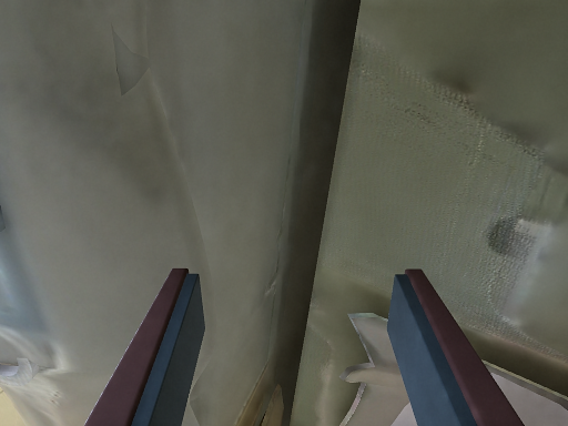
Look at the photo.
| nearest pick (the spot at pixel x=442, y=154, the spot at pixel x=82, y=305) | spot at pixel x=82, y=305 |
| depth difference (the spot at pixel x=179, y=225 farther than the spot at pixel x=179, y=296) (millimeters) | 39 |
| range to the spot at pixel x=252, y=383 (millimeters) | 378 |
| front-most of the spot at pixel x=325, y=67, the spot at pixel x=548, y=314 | spot at pixel x=548, y=314 |
